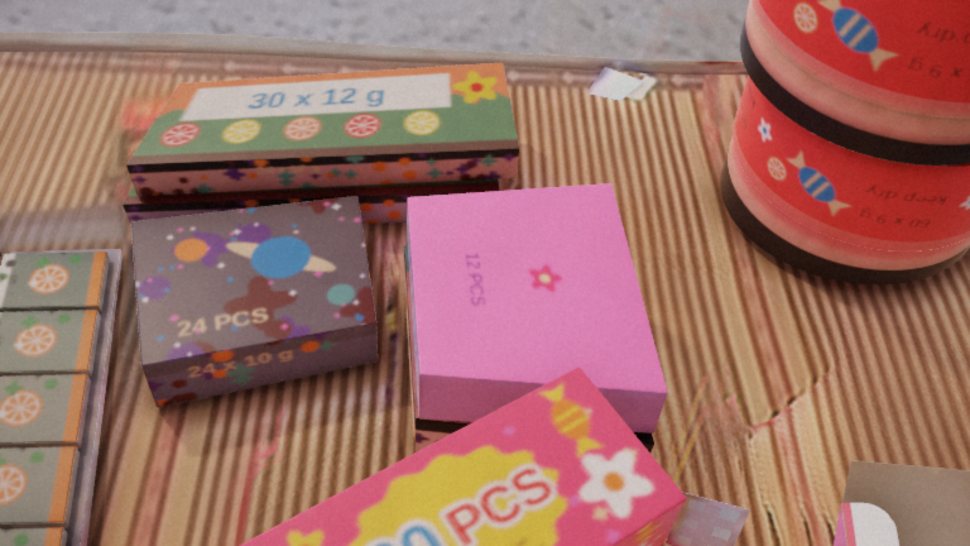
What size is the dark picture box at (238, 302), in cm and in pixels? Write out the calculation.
Physical span ≈ 14.3 cm
Edge pixels: (137, 315), (371, 286)
Span in the image = √((371 - 137)² + (315 - 286)²) = 236 px
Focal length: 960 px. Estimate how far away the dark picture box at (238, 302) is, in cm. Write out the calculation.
Distance = focal length · physical span / span in the image = 960 · 14.3 / 236 = 58.2 cm
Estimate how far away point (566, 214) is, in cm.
58.3
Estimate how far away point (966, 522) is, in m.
0.314
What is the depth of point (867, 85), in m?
0.540
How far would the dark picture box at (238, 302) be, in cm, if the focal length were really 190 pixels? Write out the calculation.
Distance = focal length · physical span / span in the image = 190 · 14.3 / 236 = 11.5 cm
